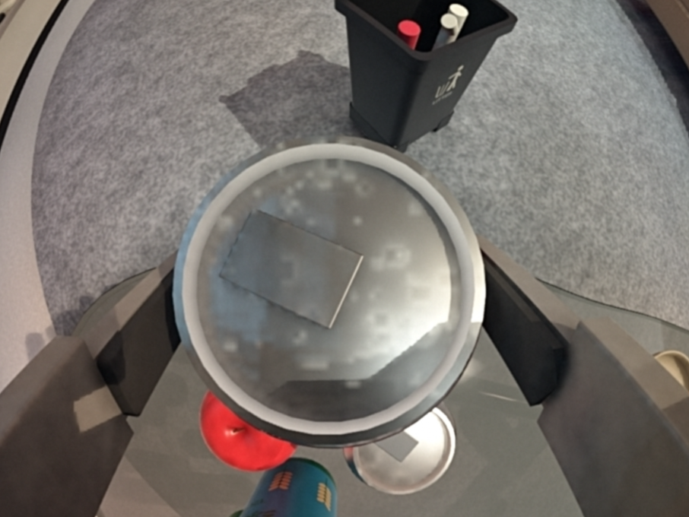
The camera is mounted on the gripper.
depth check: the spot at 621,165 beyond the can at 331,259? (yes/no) yes
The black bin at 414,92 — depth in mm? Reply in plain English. Around 465 mm.
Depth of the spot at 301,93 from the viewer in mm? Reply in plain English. It's roughly 749 mm from the lens.
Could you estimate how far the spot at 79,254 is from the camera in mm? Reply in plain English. Close to 664 mm.
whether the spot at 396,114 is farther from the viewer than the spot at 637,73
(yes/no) no
